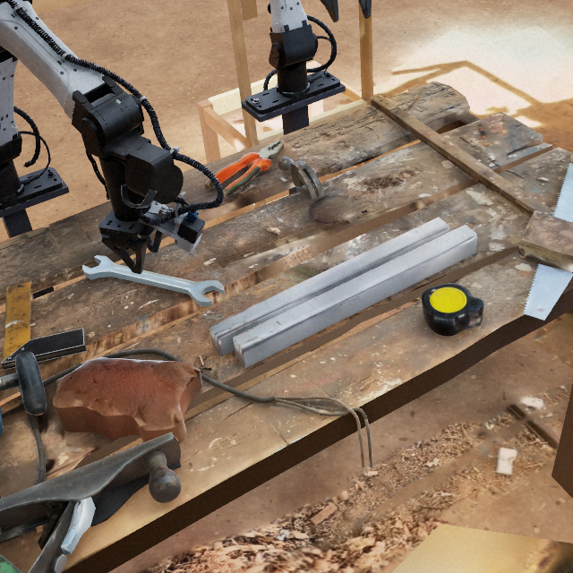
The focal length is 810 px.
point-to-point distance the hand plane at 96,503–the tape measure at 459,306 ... 55.7 cm.
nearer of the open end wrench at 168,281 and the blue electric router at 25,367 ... The blue electric router.
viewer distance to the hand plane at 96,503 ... 99.1 cm.
